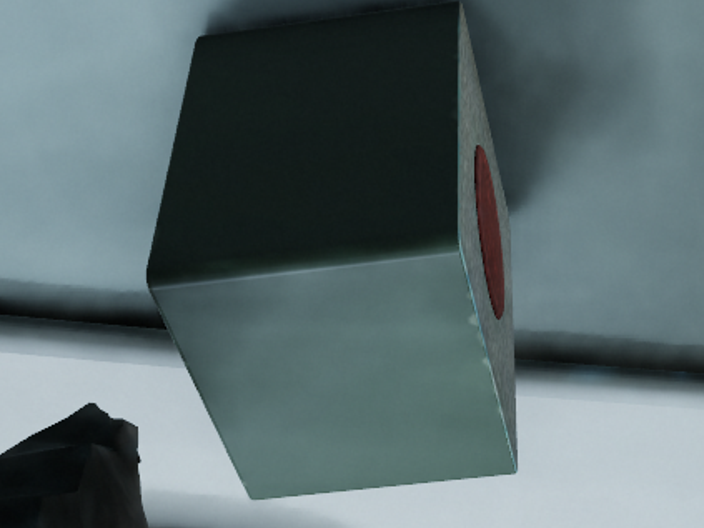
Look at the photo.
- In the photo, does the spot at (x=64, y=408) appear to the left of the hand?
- yes
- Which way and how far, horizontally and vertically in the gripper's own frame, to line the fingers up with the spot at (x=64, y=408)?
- 5.1 cm left, then 2.1 cm down
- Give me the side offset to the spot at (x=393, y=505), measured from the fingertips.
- 0.8 cm left
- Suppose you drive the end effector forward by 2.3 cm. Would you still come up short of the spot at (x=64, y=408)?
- yes
